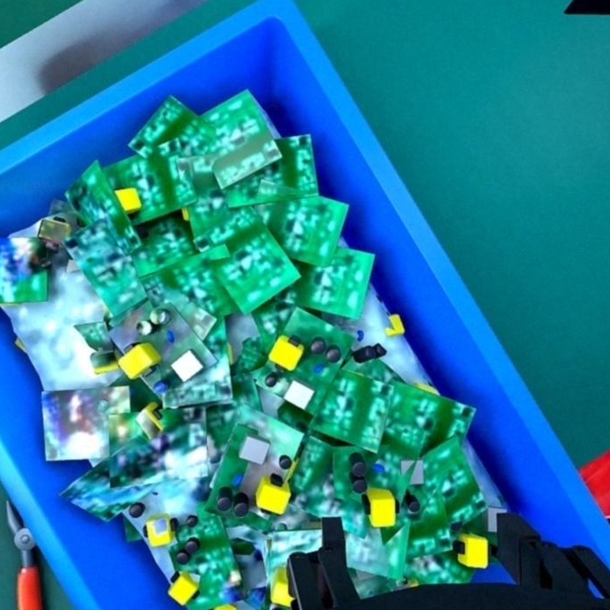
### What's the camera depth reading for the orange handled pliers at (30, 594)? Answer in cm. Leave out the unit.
31.0

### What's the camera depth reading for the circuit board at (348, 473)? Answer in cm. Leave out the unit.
26.1

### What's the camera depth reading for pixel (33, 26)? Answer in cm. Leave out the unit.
33.5

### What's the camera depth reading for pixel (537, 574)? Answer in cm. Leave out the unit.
16.1

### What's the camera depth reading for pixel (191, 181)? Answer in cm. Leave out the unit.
25.2

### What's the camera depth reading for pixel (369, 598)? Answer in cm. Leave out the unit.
13.3

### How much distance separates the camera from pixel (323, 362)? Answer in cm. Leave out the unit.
26.5

